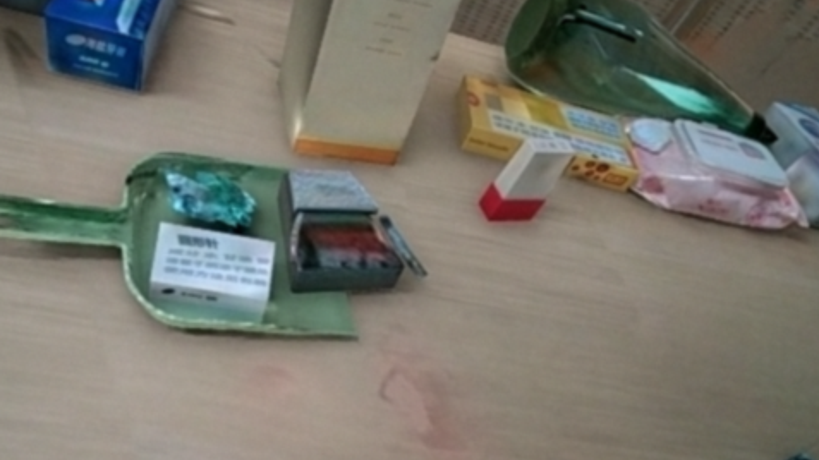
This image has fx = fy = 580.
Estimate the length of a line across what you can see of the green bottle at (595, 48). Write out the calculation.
True size ≈ 21.6 cm
Edge pixels: (513, 21), (739, 96)
Apparent size = √((739 − 513)² + (96 − 21)²) = 238 px
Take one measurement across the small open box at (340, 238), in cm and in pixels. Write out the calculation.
True size ≈ 7.4 cm
Edge pixels: (337, 171), (343, 291)
Apparent size = √((343 − 337)² + (291 − 171)²) = 120 px
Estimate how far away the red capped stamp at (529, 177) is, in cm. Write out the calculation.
True size ≈ 7.0 cm
Edge pixels: (495, 221), (561, 139)
Apparent size = √((561 − 495)² + (221 − 139)²) = 105 px
Distance from the camera = focal length × true size ÷ apparent size = 580 × 7.0 ÷ 105 = 38.7 cm
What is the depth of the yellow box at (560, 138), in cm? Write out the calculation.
True size ≈ 15.2 cm
Edge pixels: (457, 109), (638, 161)
Apparent size = √((638 − 457)² + (161 − 109)²) = 188 px
Distance from the camera = focal length × true size ÷ apparent size = 580 × 15.2 ÷ 188 = 46.9 cm
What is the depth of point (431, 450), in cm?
28.3
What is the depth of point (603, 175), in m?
0.467
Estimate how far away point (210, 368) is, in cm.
28.1
